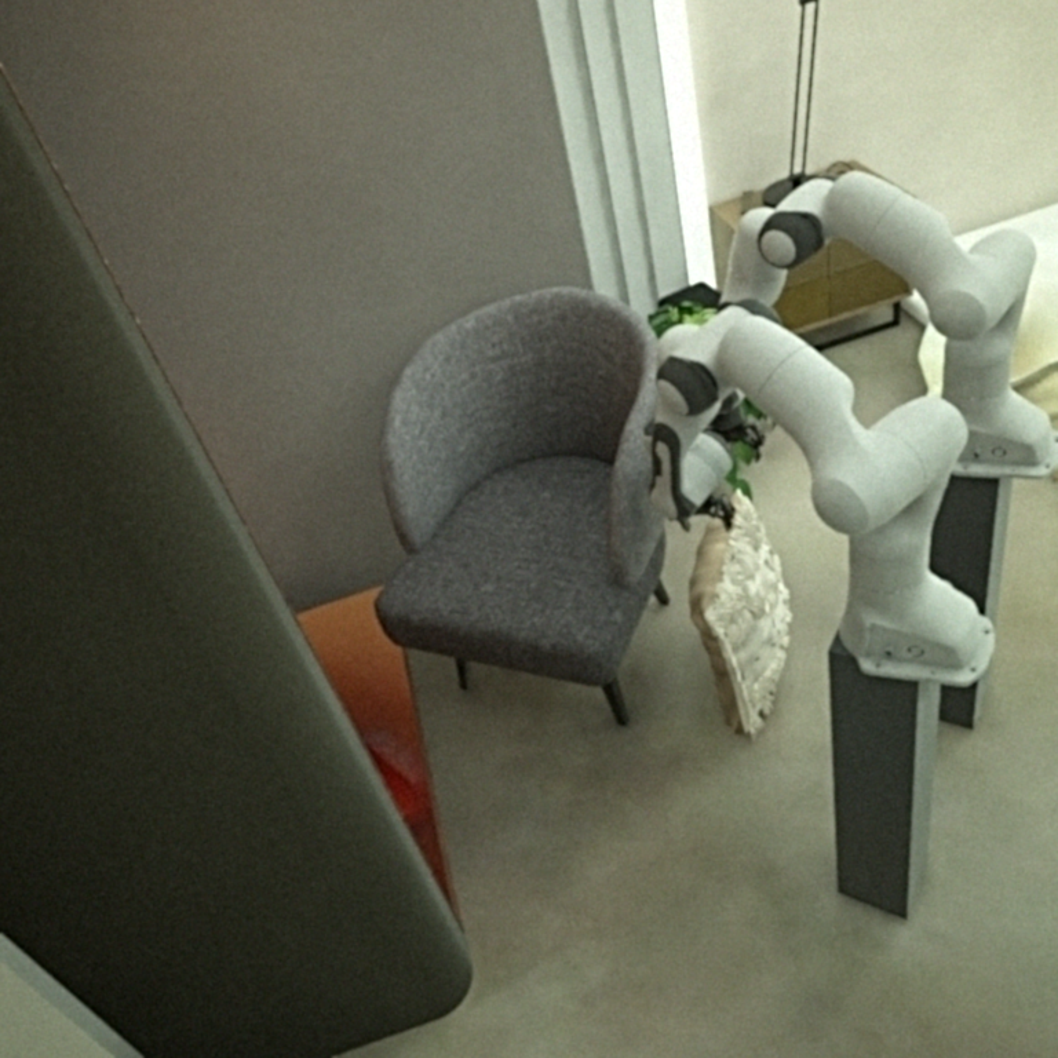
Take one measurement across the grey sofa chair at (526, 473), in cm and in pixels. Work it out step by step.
True size ≈ 93.3 cm
Endpoints: (519, 671), (533, 292)
Size in pixels = √((533 − 519)² + (671 − 292)²) = 379 px
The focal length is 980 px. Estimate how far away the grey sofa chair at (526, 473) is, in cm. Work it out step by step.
Distance from the camera = focal length × true size ÷ size in pixels = 980 × 93.3 ÷ 379 = 241.3 cm
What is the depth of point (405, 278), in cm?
245.0
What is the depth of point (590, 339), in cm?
238.4
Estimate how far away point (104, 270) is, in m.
1.101
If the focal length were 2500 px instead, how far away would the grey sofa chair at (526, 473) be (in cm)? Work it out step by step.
Distance from the camera = focal length × true size ÷ size in pixels = 2500 × 93.3 ÷ 379 = 615.4 cm
